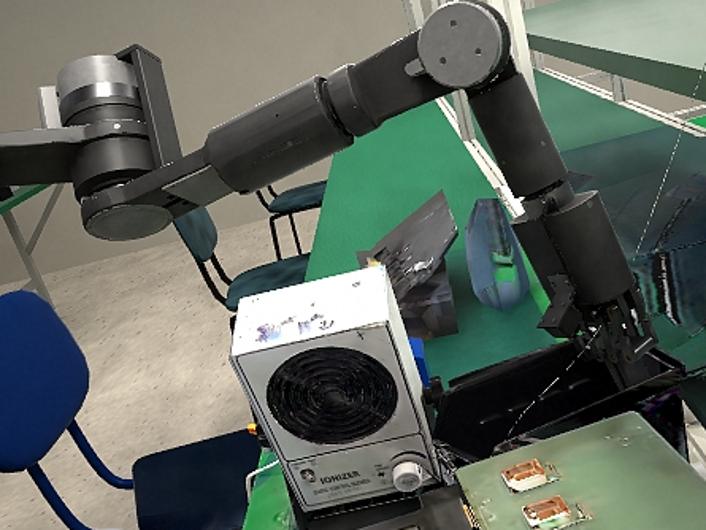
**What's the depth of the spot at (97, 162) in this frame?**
It's 66.0 centimetres away.

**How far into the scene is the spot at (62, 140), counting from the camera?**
65.9 centimetres.

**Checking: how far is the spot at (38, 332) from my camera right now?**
Looks like 148.8 centimetres.

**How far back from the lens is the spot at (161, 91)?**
I'd estimate 70.2 centimetres.

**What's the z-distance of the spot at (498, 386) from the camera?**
Estimated at 71.2 centimetres.

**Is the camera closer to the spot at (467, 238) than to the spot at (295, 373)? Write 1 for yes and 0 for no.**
0

